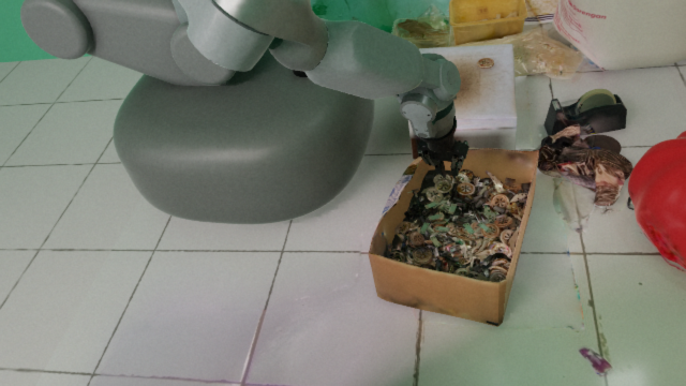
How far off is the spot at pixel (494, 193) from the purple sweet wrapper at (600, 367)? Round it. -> 0.42 metres
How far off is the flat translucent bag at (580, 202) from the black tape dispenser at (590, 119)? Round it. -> 0.23 metres
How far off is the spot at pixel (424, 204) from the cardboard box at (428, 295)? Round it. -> 0.25 metres
